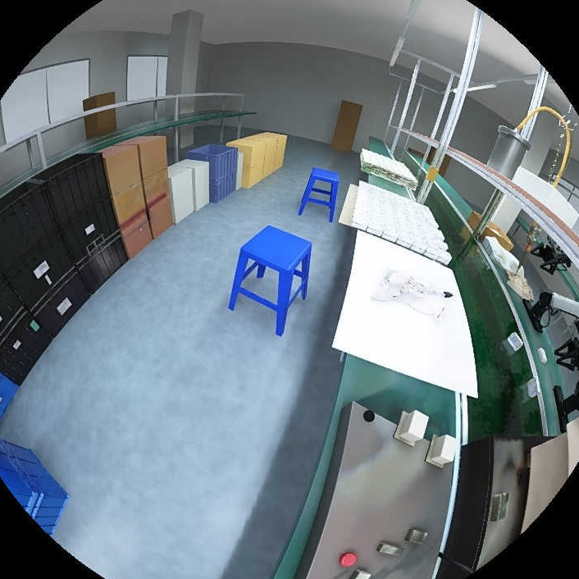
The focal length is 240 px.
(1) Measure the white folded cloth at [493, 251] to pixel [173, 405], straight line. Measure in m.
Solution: 1.850 meters
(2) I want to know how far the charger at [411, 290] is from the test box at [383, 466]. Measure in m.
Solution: 0.440 meters
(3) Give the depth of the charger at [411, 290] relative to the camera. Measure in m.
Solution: 0.565 meters
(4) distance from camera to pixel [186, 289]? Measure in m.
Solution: 1.447 meters
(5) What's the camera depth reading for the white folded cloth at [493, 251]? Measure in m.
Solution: 0.944 meters
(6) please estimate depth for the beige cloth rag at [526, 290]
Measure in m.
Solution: 0.758 meters
